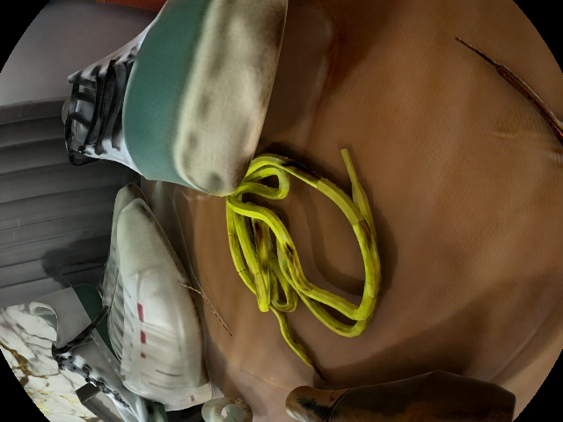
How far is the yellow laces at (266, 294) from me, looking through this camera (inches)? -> 3.8 inches.
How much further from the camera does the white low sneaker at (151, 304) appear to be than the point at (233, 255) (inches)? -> 1.6 inches.
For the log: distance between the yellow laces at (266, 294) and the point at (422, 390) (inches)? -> 3.1 inches.
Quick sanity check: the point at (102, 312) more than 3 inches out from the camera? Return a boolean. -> True
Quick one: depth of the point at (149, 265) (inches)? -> 6.0 inches.
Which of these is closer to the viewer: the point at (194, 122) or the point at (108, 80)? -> The point at (194, 122).
